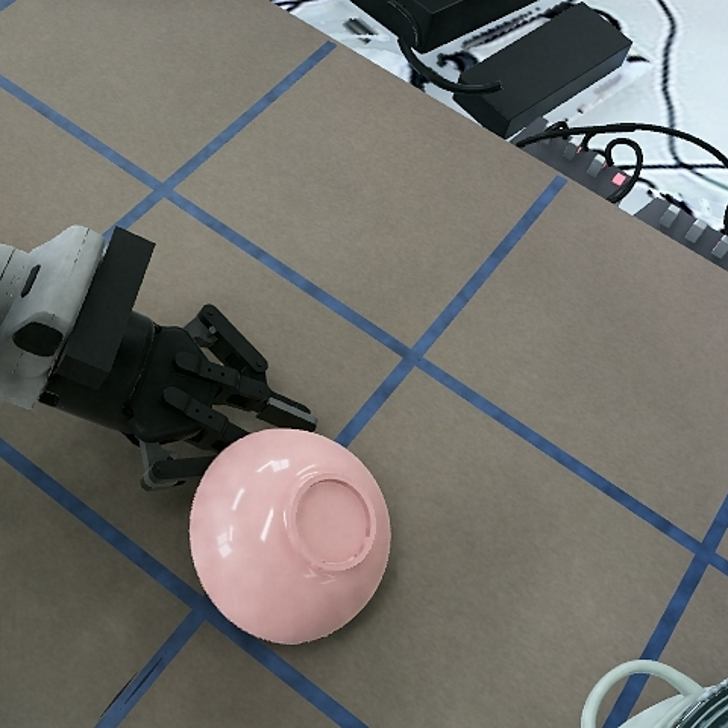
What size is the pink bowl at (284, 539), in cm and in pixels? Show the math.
True size ≈ 12.5 cm
Edges: (214, 459), (362, 608)
Apparent size = √((362 - 214)² + (608 - 459)²) = 210 px
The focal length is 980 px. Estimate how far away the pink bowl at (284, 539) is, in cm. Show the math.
Depth = focal length · true size / apparent size = 980 · 12.5 / 210 = 58.3 cm
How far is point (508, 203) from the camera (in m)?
0.815
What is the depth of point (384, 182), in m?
0.812
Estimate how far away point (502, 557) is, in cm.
65.4
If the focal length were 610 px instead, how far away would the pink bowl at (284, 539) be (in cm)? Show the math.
Depth = focal length · true size / apparent size = 610 · 12.5 / 210 = 36.3 cm
